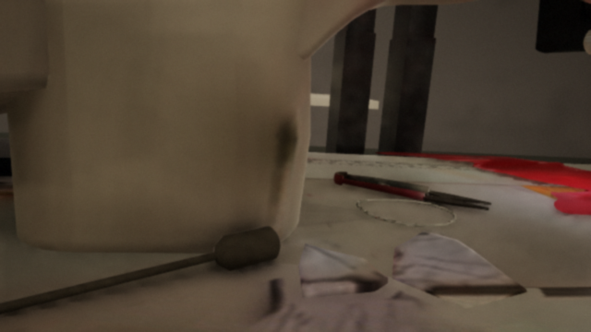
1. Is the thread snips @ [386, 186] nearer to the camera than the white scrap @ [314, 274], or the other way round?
The white scrap.
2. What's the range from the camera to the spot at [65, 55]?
Approx. 0.156 m.
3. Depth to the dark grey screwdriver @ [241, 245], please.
Approx. 0.161 m.
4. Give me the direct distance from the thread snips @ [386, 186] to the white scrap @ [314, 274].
Approx. 0.144 m.
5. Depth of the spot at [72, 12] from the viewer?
Approx. 0.153 m.
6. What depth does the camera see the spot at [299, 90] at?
Approx. 0.183 m.
